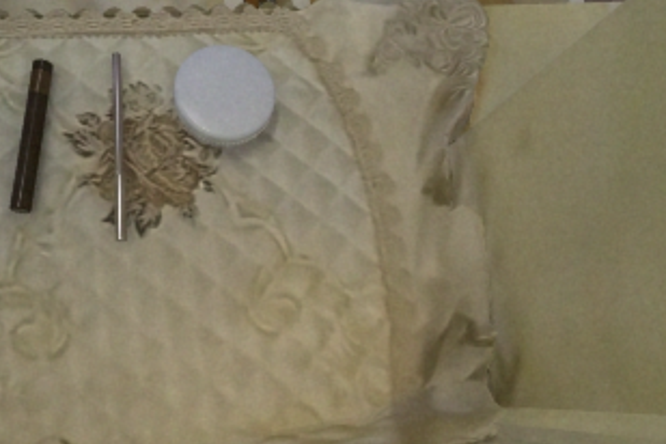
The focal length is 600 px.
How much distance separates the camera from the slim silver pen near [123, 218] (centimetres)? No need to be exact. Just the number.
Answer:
44
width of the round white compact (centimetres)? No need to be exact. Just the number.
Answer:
8
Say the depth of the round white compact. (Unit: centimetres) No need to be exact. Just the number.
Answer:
45
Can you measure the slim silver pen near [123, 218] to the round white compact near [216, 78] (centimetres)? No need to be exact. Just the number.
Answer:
13
